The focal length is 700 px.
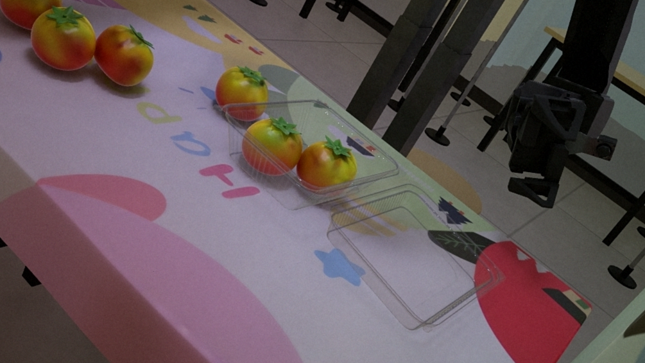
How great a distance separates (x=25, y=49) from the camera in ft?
2.624

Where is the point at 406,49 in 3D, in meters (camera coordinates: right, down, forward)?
(0.158, -0.248, 1.316)

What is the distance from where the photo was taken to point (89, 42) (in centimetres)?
78.4

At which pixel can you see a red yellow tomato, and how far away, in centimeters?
(71,31), 76.7 centimeters

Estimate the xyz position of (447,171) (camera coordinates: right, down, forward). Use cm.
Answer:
(35.7, -2.9, 200.4)

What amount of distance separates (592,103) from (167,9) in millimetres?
714

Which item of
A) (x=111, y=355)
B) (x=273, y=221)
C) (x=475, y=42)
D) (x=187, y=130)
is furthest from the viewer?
(x=475, y=42)

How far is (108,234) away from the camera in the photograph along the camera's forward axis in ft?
1.988

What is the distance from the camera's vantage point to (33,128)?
682mm

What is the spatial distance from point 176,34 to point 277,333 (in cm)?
60.2

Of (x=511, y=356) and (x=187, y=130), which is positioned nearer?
(x=511, y=356)

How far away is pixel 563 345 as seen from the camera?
83.9cm

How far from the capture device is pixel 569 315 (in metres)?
0.913

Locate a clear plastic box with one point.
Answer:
(412, 285)

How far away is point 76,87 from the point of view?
78.7 centimetres

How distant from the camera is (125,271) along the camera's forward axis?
58.0 cm

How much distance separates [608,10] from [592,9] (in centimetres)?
2.4

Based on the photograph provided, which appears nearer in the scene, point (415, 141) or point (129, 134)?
point (129, 134)

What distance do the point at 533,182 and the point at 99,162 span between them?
0.571 metres
